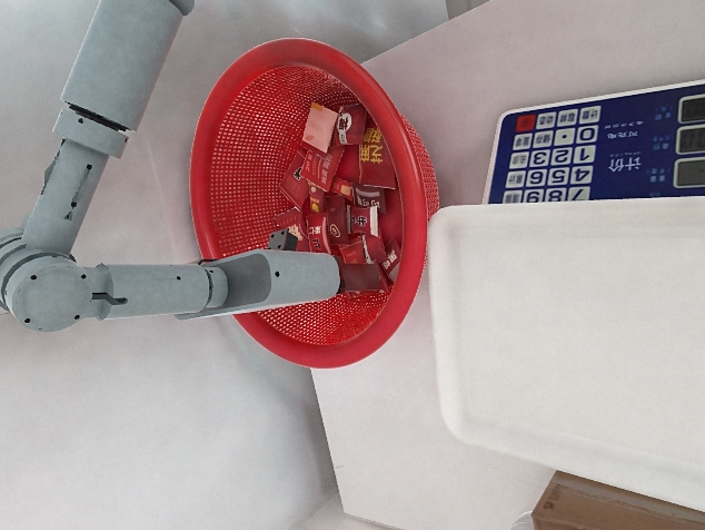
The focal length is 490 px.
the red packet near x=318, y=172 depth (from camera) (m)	0.619
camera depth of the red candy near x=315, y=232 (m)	0.649
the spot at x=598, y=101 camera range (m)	0.403
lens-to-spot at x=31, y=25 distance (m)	0.532
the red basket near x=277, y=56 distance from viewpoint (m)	0.489
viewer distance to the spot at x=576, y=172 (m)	0.393
